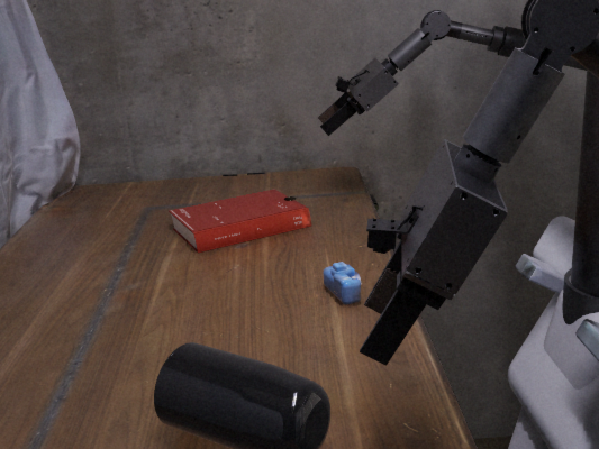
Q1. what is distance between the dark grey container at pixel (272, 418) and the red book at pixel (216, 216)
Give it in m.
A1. Roughly 0.73 m.

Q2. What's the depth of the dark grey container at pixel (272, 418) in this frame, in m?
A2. Roughly 0.67 m.

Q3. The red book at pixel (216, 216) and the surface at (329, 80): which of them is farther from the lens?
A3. The surface at (329, 80).

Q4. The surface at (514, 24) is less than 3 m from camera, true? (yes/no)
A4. Yes.

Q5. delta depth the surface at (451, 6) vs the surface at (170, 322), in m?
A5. Roughly 0.63 m.

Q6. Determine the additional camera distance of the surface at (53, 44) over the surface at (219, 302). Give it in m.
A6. Roughly 0.58 m.

